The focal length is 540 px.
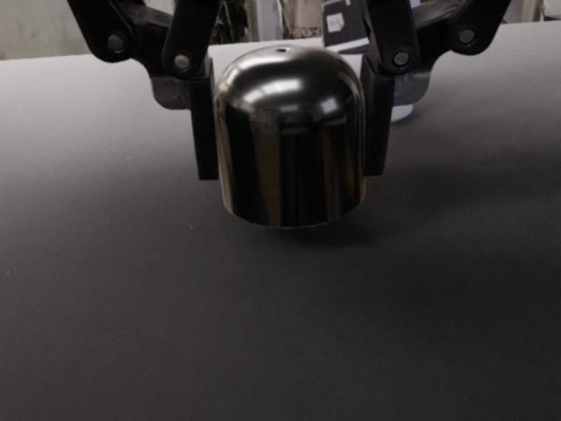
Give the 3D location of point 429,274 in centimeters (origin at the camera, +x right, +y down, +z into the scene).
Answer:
(4.8, 2.0, 17.2)

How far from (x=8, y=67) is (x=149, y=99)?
20.9cm

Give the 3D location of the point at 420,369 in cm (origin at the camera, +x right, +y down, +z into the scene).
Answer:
(3.5, 4.0, 13.5)

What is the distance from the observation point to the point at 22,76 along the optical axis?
0.457 metres

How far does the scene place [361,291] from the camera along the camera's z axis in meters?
0.166

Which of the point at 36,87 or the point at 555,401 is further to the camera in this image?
the point at 36,87

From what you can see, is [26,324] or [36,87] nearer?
[26,324]

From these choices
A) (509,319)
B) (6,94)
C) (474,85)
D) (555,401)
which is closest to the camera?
(555,401)

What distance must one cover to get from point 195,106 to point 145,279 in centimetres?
5.9

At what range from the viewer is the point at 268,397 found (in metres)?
0.130

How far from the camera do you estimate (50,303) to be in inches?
6.60

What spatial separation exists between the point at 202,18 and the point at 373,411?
0.366 ft

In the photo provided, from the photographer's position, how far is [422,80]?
170 millimetres

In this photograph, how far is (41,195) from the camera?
24.0cm

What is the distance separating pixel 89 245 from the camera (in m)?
0.199

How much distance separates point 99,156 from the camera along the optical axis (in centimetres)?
28.0
